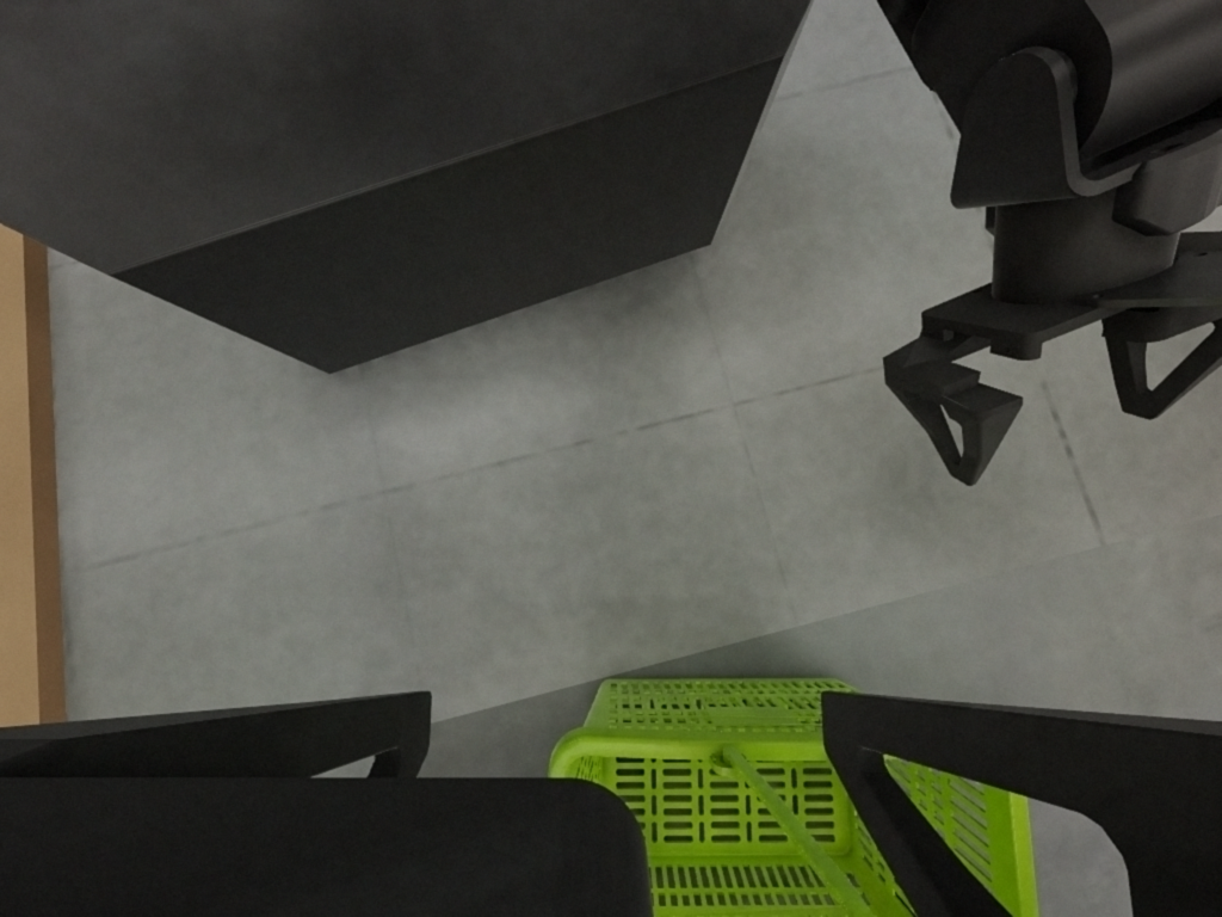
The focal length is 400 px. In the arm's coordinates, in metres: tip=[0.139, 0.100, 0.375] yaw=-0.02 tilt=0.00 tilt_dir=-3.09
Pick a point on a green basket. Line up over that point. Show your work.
Green basket: at (586, 757)
Where the gripper would land: (614, 545)
Gap right in the image ≈ -0.026 m
Gap up in the image ≈ -0.180 m
Image right, in the arm's axes = (cos(yaw), sin(yaw)) = (cos(-0.02), sin(-0.02)) = (1.000, -0.020)
Image up, in the arm's axes = (-sin(yaw), cos(yaw)) = (0.020, 1.000)
Move = gap right × image right + gap up × image up = -0.026 × (1.000, -0.020) + (-0.180) × (0.020, 1.000) = (-0.030, -0.179) m
New position = tip + move = (0.139, 0.100) + (-0.030, -0.179) = (0.109, -0.079) m
Distance to move = √((-0.030)² + (-0.179)²) = 0.181 m
Lined up already (within 0.02 m)? 0.181 ≥ 0.02, so no
